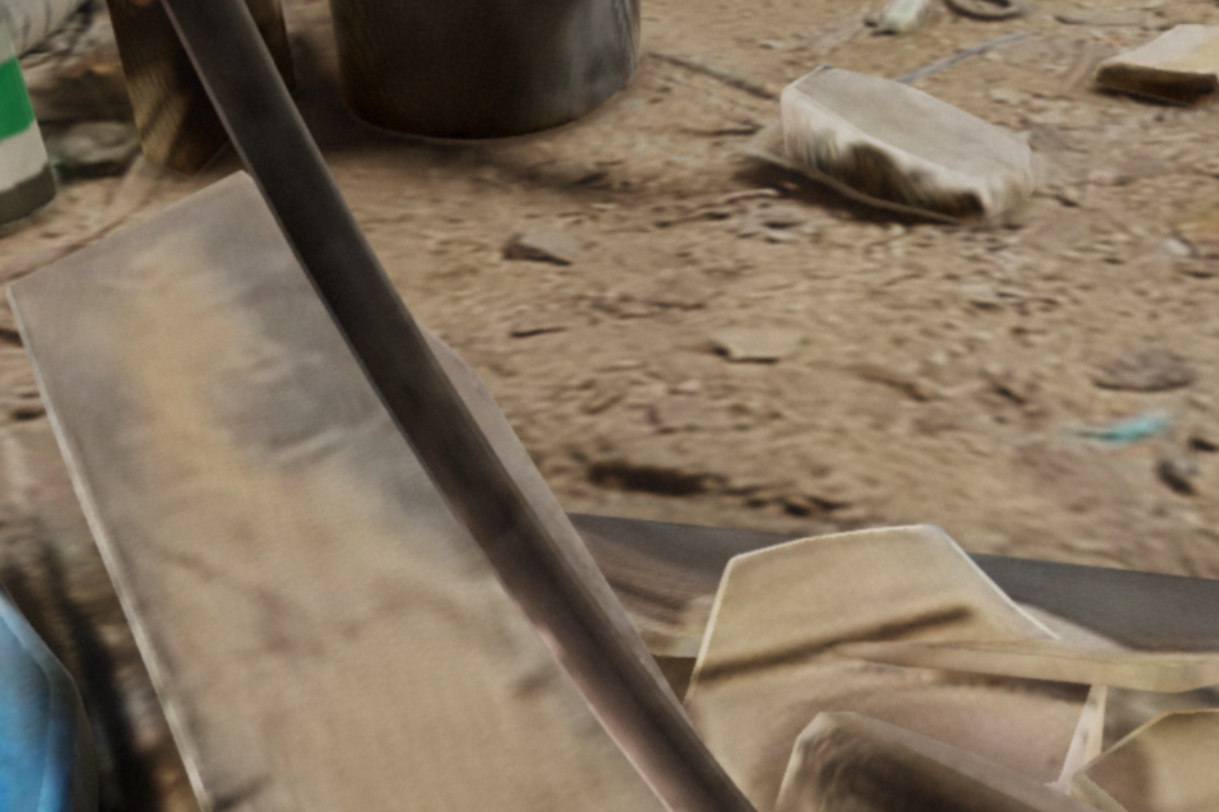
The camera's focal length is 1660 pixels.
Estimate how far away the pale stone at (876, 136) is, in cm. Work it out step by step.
Real size ≈ 8.5 cm
Opposite edges: (781, 105), (1033, 189)
Size in pixels = sqrt((1033 - 781)^2 + (189 - 105)^2) = 266 px
Depth = focal length * real size / size in pixels = 1660 * 8.5 / 266 = 53.0 cm
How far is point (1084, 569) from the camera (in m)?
0.281
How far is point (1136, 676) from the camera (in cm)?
22.4
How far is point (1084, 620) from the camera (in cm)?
25.0
